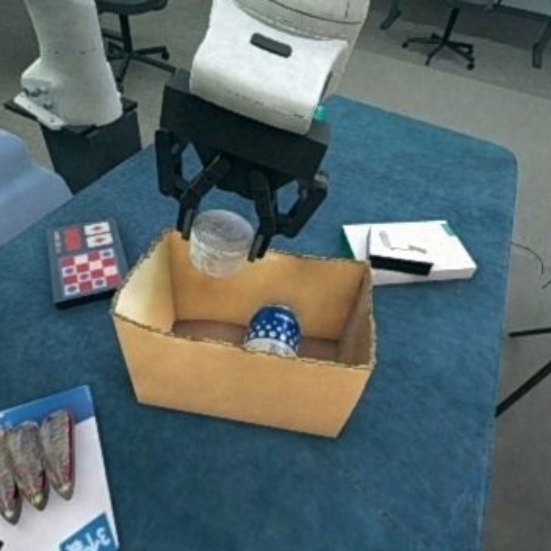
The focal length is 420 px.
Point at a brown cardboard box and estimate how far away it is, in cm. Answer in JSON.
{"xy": [165, 327], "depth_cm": 51.8}
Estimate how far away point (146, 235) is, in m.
0.664
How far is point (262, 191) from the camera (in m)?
0.324
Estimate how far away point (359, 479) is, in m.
0.441
